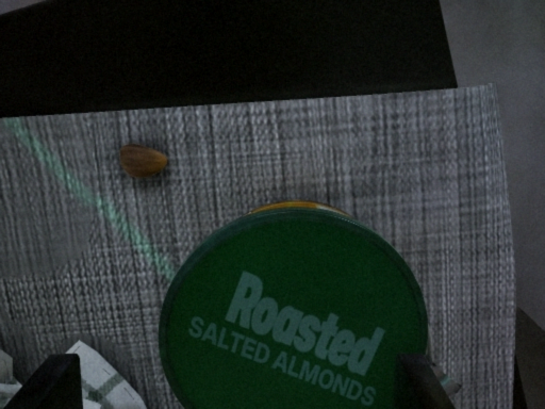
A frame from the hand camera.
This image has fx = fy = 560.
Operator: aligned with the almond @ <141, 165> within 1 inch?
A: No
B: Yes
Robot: A
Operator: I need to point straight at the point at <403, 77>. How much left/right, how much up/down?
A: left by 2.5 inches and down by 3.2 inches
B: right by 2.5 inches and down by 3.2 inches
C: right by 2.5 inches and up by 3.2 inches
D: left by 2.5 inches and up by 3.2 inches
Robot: C
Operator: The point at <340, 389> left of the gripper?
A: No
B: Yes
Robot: A
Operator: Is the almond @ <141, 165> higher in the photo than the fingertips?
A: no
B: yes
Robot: B
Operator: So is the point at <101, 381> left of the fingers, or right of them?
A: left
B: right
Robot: A
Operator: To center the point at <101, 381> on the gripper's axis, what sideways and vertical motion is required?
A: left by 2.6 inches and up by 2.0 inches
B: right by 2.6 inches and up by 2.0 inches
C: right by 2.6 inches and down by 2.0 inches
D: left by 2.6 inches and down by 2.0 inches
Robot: D
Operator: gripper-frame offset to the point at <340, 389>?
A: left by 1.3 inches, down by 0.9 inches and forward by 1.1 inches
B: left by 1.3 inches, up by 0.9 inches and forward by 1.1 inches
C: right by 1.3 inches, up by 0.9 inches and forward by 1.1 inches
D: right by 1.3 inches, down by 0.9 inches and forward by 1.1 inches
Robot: D
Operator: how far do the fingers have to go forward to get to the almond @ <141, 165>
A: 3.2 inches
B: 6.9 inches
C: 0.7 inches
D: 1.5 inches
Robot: A
